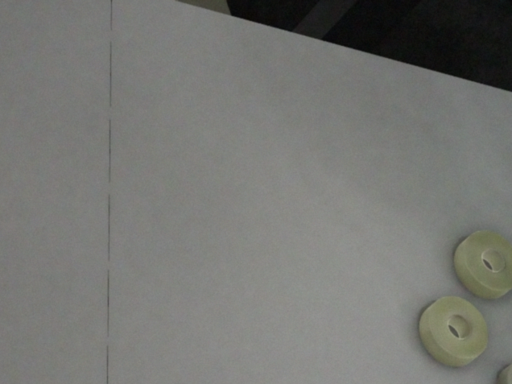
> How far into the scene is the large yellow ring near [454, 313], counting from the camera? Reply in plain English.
2.15m or so.
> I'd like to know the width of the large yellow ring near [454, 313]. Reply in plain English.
0.06m wide.
